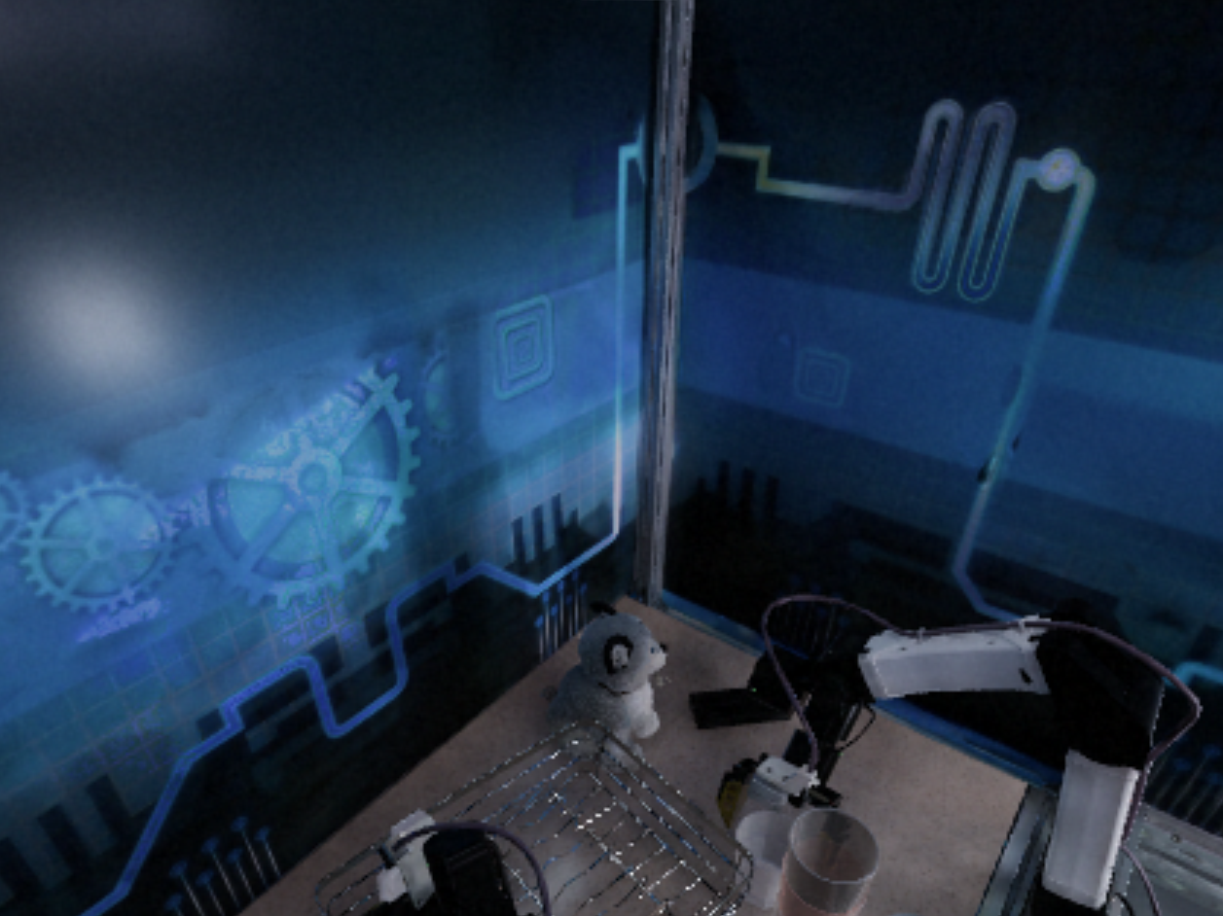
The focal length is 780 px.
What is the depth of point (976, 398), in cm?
96.7
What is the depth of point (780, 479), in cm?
120.2
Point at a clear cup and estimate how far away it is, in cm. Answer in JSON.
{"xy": [818, 864], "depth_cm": 81.7}
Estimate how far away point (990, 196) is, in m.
0.860
